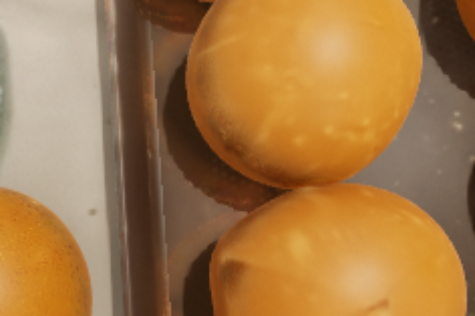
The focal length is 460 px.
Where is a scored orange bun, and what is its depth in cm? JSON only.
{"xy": [298, 298], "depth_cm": 15.6}
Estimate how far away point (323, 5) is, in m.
0.165
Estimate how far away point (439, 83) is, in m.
0.232
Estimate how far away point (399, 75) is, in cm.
17.2
